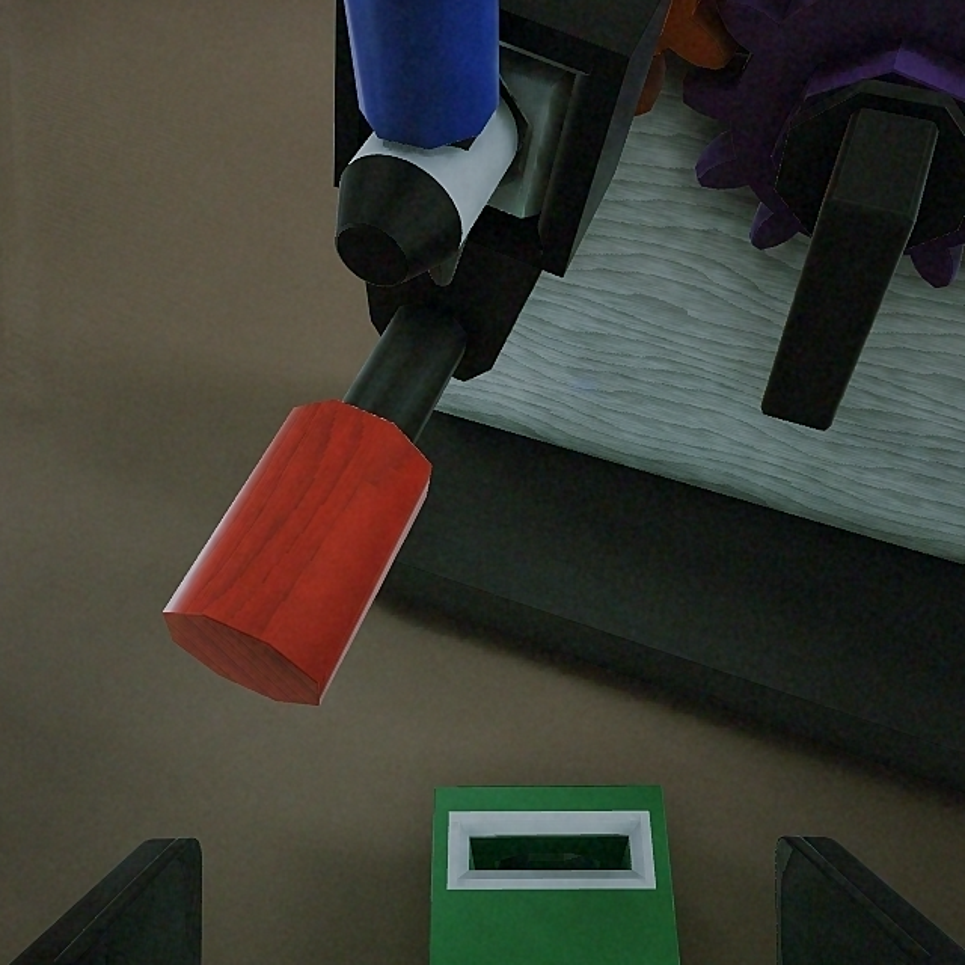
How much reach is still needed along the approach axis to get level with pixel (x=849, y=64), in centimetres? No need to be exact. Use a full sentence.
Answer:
The approach-axis offset between the TCP and pixel (x=849, y=64) is 2 centimetres.
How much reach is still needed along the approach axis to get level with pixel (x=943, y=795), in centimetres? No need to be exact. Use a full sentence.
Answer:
The approach-axis offset between the TCP and pixel (x=943, y=795) is 12 centimetres.
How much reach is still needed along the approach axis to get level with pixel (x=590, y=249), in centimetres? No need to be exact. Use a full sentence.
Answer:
The approach-axis offset between the TCP and pixel (x=590, y=249) is 9 centimetres.
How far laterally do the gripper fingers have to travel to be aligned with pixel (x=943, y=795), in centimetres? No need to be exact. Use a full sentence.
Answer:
Measured left/right from the fingertips, pixel (x=943, y=795) sits 11 centimetres to the right.
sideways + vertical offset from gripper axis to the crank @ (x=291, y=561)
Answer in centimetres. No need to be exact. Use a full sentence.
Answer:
Move the gripper 2 centimetres to the left and 4 centimetres up.
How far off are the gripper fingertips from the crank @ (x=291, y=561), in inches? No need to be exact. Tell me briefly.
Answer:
The crank @ (x=291, y=561) lies roughly 2 inches from the fingertips.
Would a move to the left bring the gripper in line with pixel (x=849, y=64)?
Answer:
No.
